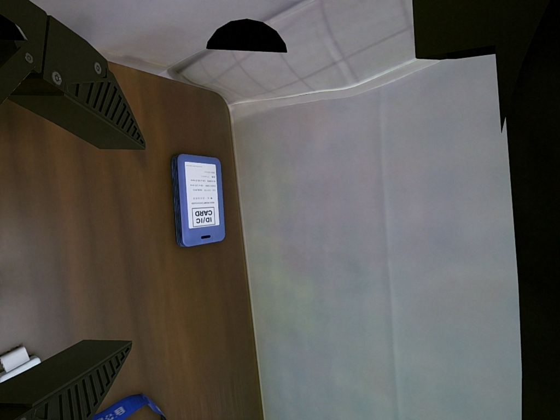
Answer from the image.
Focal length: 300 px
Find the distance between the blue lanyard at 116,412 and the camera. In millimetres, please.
287 millimetres
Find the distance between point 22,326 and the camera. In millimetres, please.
241 millimetres
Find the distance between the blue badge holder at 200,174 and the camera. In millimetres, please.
374 millimetres
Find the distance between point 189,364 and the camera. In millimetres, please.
366 millimetres
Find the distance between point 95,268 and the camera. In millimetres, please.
287 millimetres
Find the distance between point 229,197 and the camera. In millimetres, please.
436 millimetres
